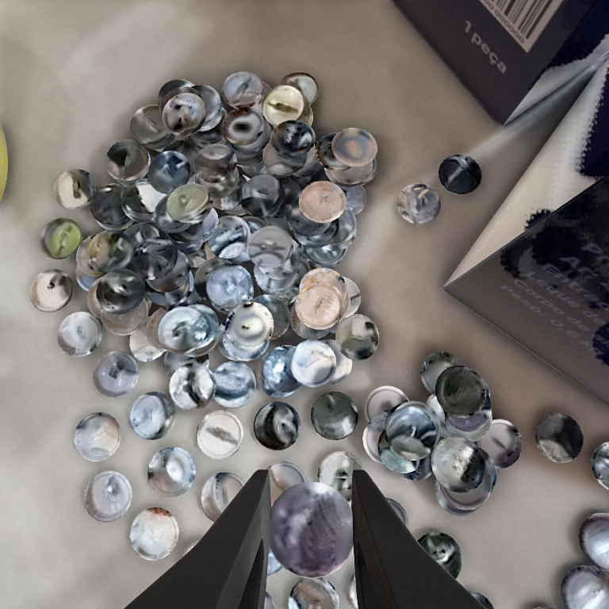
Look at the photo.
Give me the depth of the purple-grey disc at <294, 541>. Use centimeters. Answer in JSON.

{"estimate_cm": 9.9}

The point at <275, 298> vs the point at <576, 210>, which is nearer the lens? Answer in JSON.

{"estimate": "point at <576, 210>"}

Need depth of the point at <496, 280> from the camera. Use centimeters. Answer in JSON.

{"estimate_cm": 15.1}

